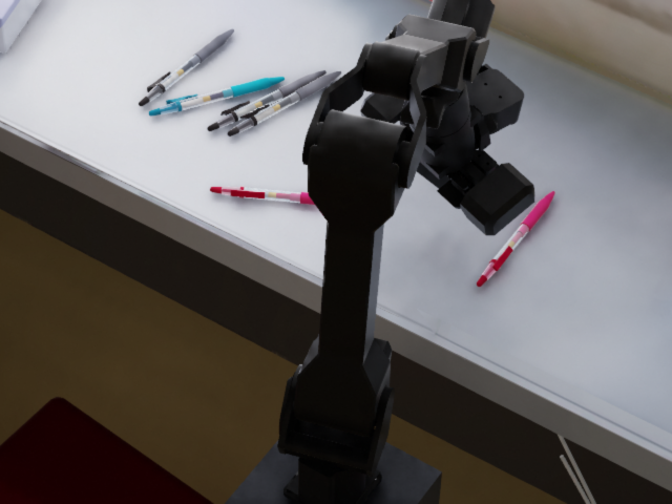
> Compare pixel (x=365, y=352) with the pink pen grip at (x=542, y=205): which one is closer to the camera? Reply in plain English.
Comparing pixel (x=365, y=352) with the pink pen grip at (x=542, y=205), the nearer to the camera is pixel (x=365, y=352).
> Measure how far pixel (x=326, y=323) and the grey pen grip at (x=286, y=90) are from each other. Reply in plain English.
distance from pixel (x=326, y=323) to the grey pen grip at (x=286, y=90) is roughly 0.5 meters
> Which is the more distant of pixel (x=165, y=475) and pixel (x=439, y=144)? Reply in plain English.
Comparing pixel (x=439, y=144) and pixel (x=165, y=475), the more distant object is pixel (x=165, y=475).
